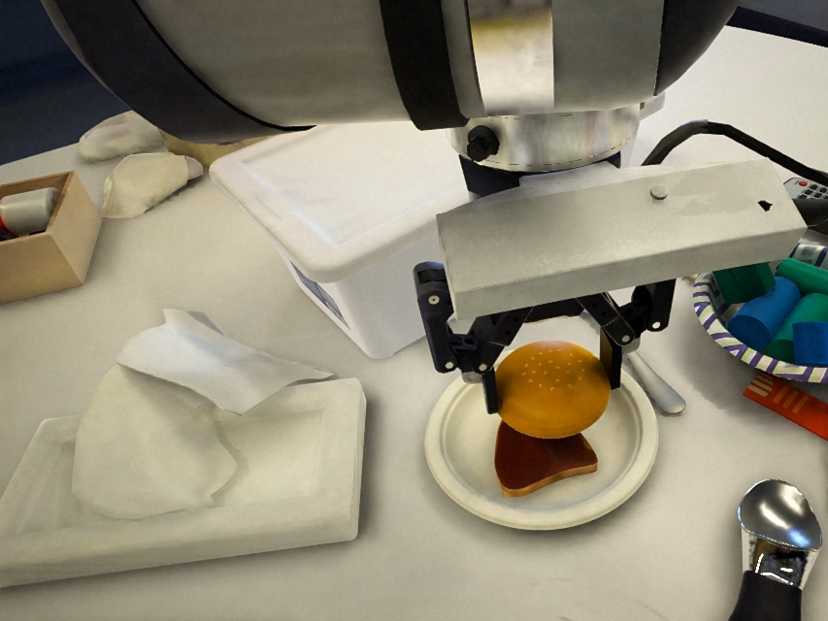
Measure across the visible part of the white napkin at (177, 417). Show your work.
True size ≈ 17.0 cm
Endpoints: (89, 508), (249, 345)
Size in the image = √((249 - 89)² + (508 - 345)²) = 228 px
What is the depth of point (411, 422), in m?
0.481
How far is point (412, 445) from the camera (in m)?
0.466
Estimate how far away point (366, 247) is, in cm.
43.6
